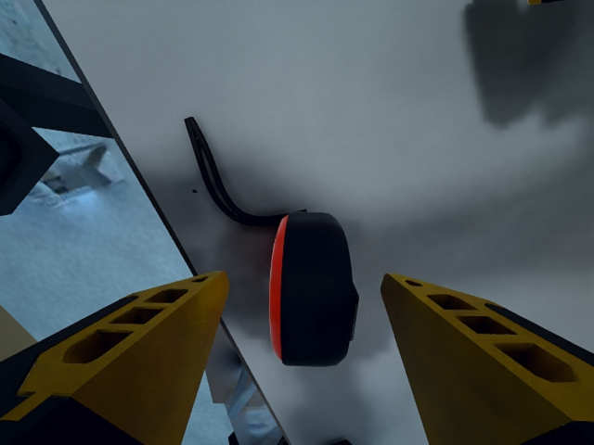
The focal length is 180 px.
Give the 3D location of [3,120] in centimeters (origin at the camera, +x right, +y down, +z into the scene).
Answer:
(-19.7, -6.9, 11.7)

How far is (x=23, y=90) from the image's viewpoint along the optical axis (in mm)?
158

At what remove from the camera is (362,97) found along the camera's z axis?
112 mm

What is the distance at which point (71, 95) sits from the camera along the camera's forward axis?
195 mm

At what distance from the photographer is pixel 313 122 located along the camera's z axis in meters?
0.118

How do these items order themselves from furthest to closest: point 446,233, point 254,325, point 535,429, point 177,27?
point 254,325 > point 446,233 > point 177,27 > point 535,429

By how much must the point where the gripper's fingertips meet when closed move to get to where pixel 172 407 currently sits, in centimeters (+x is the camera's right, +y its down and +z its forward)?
(-4.5, 3.1, -3.5)

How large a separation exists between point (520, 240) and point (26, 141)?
1.216 ft

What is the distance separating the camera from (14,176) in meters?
0.128

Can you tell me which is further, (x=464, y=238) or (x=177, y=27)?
(x=464, y=238)

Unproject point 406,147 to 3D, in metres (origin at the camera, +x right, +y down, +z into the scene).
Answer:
(0.075, -0.051, 0.121)

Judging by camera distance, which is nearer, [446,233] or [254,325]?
[446,233]

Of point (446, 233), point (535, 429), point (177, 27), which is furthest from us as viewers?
point (446, 233)

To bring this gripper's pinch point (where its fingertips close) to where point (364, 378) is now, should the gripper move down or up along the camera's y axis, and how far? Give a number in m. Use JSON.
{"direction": "down", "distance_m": 0.141}

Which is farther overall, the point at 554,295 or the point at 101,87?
the point at 554,295

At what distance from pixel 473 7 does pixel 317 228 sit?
0.152 metres

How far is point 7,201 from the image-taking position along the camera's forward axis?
13.8 cm

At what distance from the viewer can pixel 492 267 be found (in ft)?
0.481

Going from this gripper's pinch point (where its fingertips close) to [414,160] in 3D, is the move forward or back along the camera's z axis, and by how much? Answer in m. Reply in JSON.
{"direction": "forward", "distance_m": 0.029}

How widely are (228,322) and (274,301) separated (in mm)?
134

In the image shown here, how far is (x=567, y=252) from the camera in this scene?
0.461 feet

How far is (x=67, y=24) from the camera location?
105mm

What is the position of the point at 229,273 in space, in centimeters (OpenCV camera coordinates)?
(-6.0, 4.5, 15.6)

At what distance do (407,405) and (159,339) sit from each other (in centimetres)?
28.9

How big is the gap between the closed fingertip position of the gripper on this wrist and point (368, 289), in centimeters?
9.2

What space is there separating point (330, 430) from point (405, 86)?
0.370 metres
